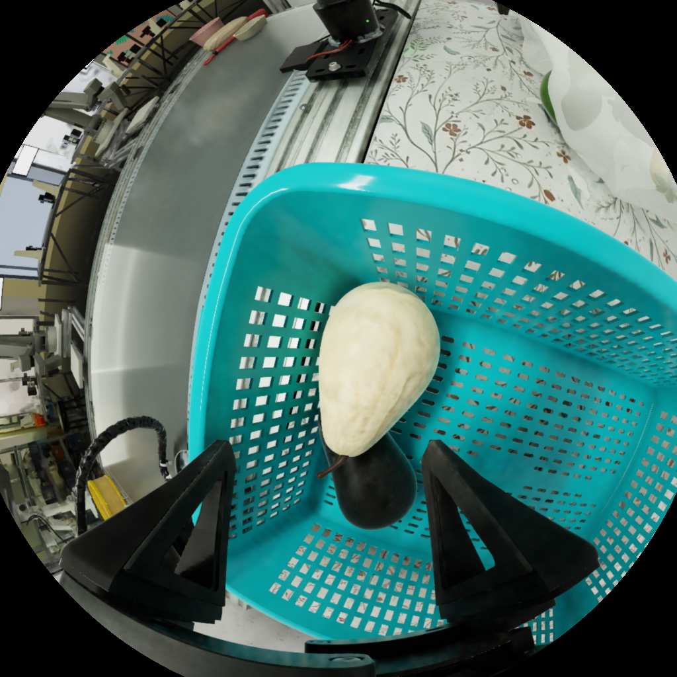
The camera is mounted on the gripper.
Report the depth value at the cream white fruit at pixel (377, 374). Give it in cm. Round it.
11 cm.
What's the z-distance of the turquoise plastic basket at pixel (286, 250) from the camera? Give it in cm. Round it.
11 cm.
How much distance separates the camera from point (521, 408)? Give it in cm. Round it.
14 cm.
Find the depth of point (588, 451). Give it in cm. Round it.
12 cm.
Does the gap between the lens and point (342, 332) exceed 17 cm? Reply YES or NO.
NO.
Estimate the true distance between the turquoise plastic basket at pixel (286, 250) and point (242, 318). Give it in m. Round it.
0.04 m.
